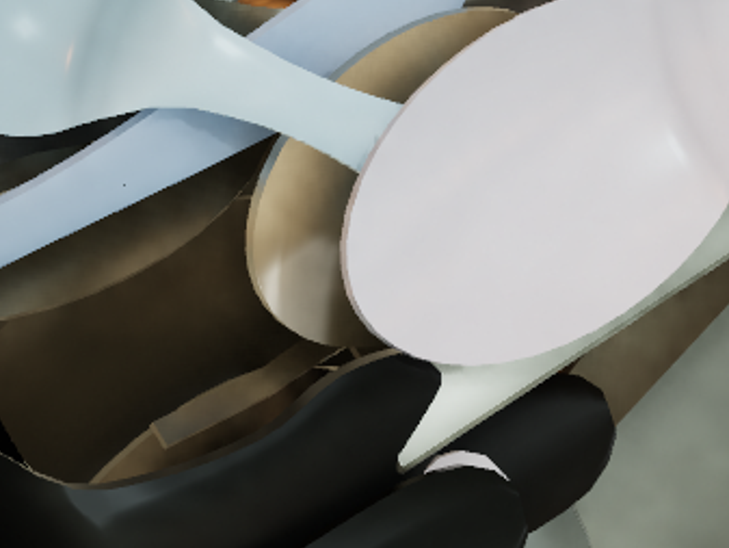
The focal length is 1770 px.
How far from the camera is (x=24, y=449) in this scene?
0.690 ft

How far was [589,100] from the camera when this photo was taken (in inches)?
8.43

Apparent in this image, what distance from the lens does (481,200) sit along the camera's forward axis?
0.678ft

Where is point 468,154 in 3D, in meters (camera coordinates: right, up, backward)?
(0.012, 0.014, -0.205)

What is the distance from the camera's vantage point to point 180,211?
0.676 ft

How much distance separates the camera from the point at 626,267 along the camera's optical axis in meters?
0.213

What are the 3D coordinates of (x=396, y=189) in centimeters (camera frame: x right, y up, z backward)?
(0.4, 0.9, -19.7)

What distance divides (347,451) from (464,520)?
1.8 cm

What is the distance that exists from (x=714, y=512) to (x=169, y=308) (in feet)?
0.317

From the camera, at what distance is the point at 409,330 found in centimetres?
19.6

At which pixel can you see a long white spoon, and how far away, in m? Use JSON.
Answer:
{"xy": [557, 126], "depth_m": 0.212}

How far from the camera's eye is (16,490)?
0.170 m

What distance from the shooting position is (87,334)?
0.693 ft

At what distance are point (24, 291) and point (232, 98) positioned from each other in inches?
1.29
